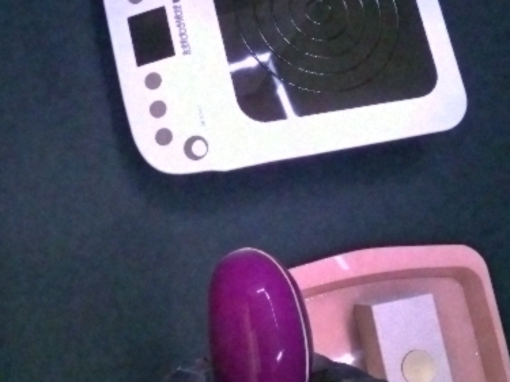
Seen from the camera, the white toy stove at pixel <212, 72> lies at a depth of 205 mm.
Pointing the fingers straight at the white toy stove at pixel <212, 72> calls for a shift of 20 mm left and 96 mm up.
